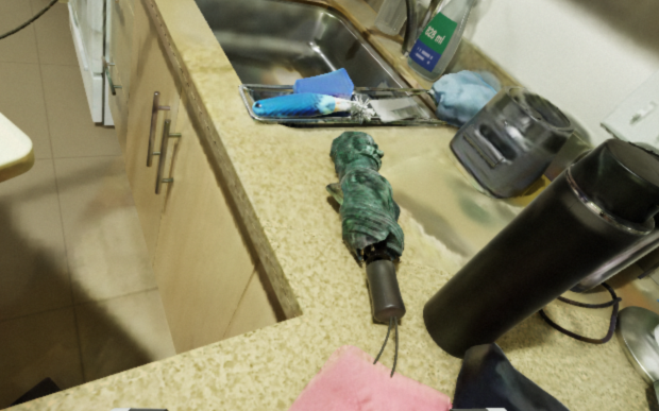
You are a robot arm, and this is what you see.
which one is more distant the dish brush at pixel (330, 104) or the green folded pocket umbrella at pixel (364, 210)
Probably the dish brush.

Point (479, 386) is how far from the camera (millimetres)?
Its depth is about 395 millimetres.

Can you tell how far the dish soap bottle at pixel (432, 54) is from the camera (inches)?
It's about 35.9 inches away.

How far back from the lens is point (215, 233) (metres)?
Its depth is about 0.705 metres.

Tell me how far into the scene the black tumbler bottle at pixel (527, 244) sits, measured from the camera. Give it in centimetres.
It's 34.7 centimetres away.

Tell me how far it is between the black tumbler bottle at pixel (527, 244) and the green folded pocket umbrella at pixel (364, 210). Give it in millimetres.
Around 181 millimetres, point to point.

